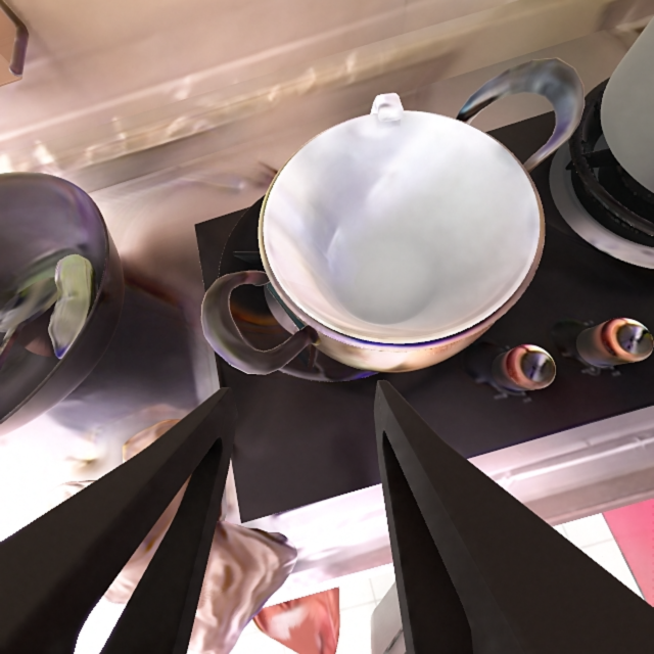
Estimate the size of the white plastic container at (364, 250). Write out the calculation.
Actual size ≈ 16.8 cm
Opposite edges: (311, 317), (491, 137)
Apparent size = sqrt((491 - 311)^2 + (317 - 137)^2) = 255 px
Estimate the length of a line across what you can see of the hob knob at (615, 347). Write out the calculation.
Actual size ≈ 4.3 cm
Opposite edges: (610, 320), (619, 364)
Apparent size = sqrt((619 - 610)^2 + (364 - 320)^2) = 45 px
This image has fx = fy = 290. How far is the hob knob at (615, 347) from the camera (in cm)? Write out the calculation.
Distance = focal length * actual size / apparent size = 290 * 4.3 / 45 = 27.7 cm
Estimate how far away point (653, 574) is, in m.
0.69
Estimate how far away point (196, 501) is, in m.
0.08
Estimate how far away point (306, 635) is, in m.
0.86
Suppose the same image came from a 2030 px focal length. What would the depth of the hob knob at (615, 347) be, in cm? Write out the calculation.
Distance = focal length * actual size / apparent size = 2030 * 4.3 / 45 = 194.0 cm
